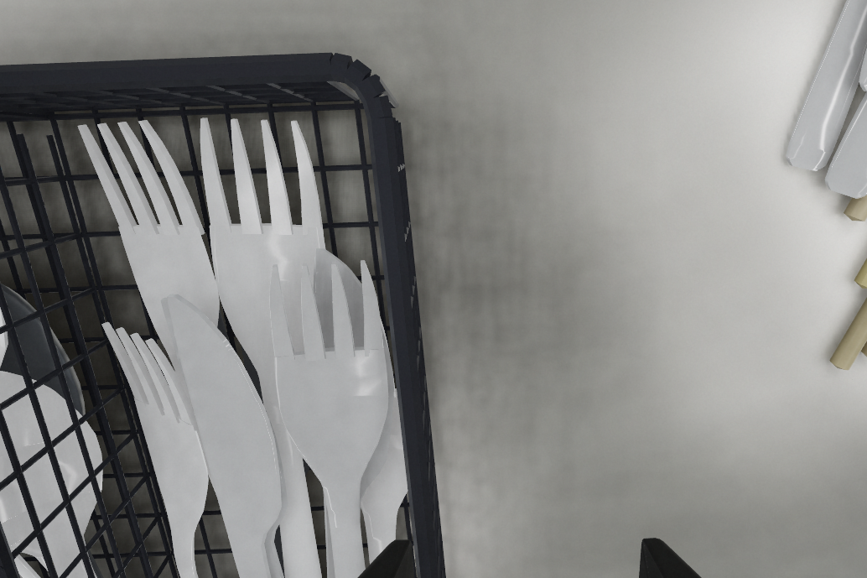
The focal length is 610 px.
Operator: wrist camera: gripper needs up or down to point at the white knife located at (216, 365)?
Robot: up
Operator: how far ahead along the gripper direction is the fork located at (153, 403)
Use cm. Just the number.
Robot: 6.1
Operator: alignment move for point (110, 183)? Use cm. Just the number. Count left and up as positive.
Robot: (+9.8, +5.4)
Operator: I need to know whether point (85, 492) is less than 5cm from the hand's fingertips. True or false?
Robot: false
Operator: After going 6.6cm forward, am I still short of the white knife located at (216, 365)? True or false?
Robot: false
Operator: Distance, please: fingertips to point (44, 406). Use cm. Just the number.
Robot: 12.8
Operator: Looking at the image, does the white knife located at (216, 365) sit to the right of the end effector? True or false?
Robot: false
Operator: Exercise: find the lateral displacement from the fingertips to the fork located at (153, 403). Use cm. Just the number. Positive means left.
Robot: +9.8
